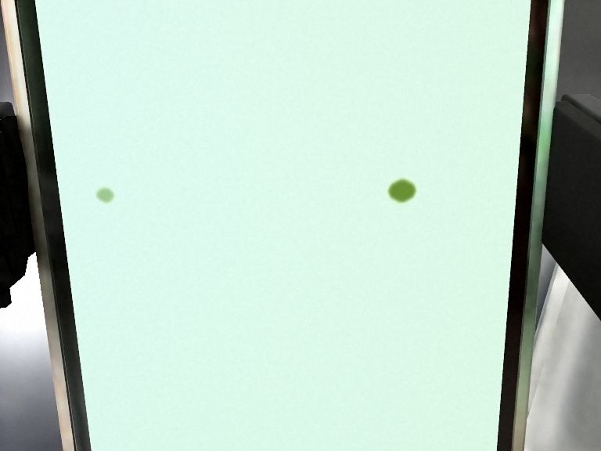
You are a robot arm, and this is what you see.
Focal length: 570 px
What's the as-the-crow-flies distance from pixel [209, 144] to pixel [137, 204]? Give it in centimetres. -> around 1.4 centimetres
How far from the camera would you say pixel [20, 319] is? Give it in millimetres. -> around 187 millimetres
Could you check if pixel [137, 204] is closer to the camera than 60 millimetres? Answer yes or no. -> no
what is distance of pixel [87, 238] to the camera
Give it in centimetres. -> around 8.3 centimetres
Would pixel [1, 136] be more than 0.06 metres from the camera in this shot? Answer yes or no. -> yes
